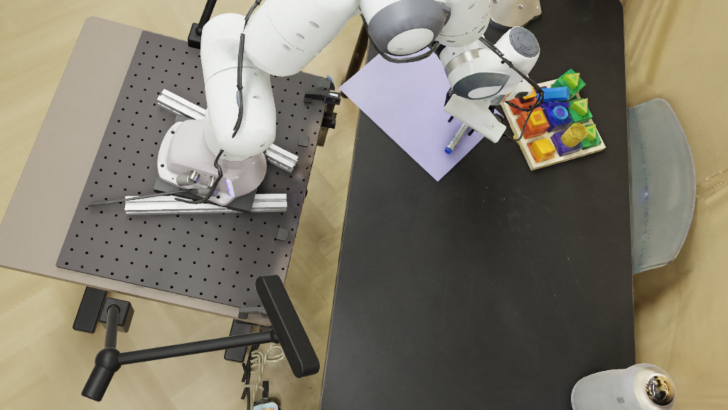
Based on this photo, what's the distance between the point at [110, 16] and the golden yellow cylinder at [579, 129]?

1.66 metres

Work out which of the golden yellow cylinder at [579, 129] and the point at [353, 369] is closer to the camera.

the point at [353, 369]

Where along the depth axis is the purple block at [563, 150], counting from the camera?

1.67 metres

i need the depth for the blue block at [557, 126]

1.68 metres

I want to know how far the purple block at [563, 150] is from the point at [89, 160].

1.08 metres

What's the spatial distance between the blue block at [557, 126] and the point at [675, 217]?

0.36 metres

Estimate the camera's range to the point at [343, 375].

1.42 metres

